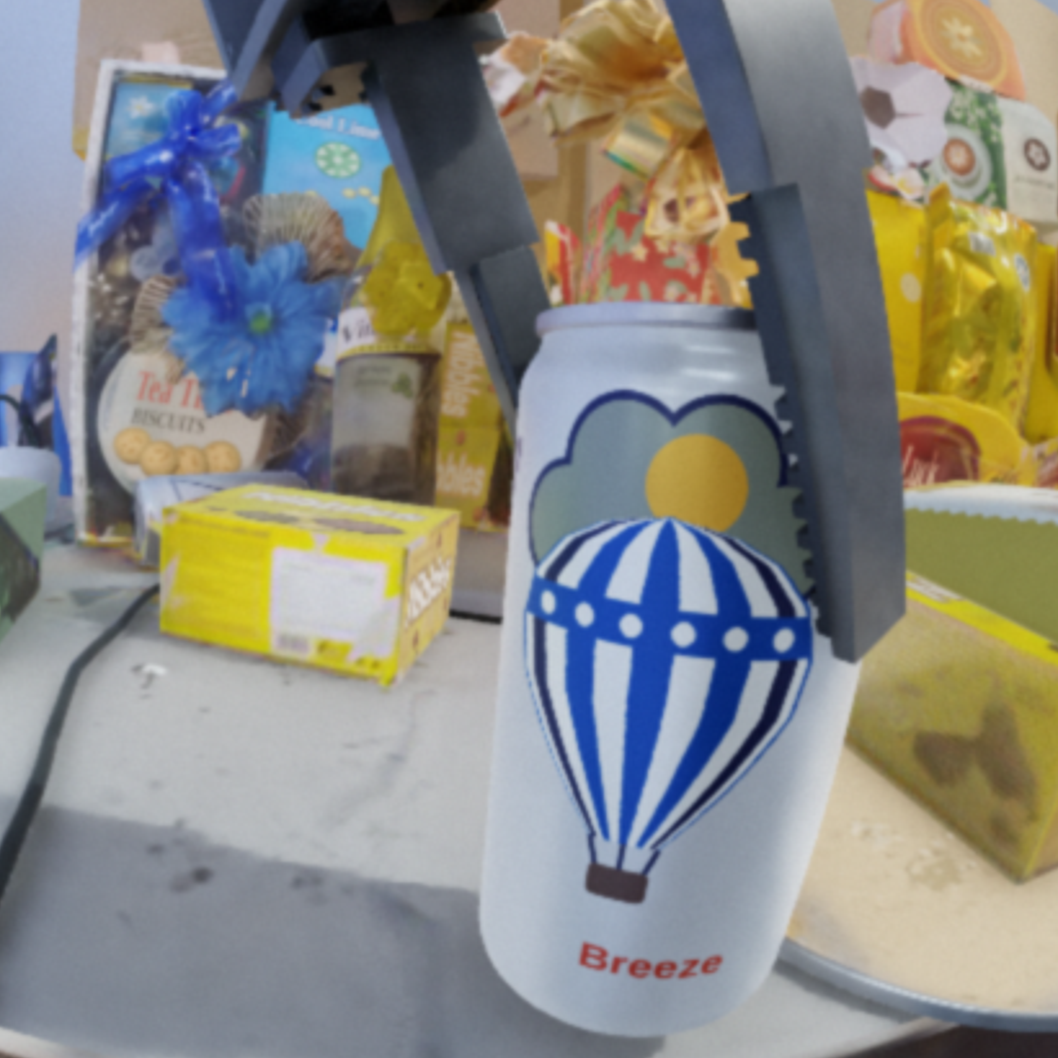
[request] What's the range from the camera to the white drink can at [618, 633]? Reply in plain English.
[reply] It's roughly 8.5 centimetres from the lens.
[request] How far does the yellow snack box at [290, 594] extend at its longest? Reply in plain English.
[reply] Roughly 13.5 centimetres at its longest.
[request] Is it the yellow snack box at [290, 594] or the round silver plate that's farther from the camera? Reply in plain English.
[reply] The farther one is the yellow snack box.
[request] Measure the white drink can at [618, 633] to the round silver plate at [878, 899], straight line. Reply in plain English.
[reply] I get 12.1 centimetres.
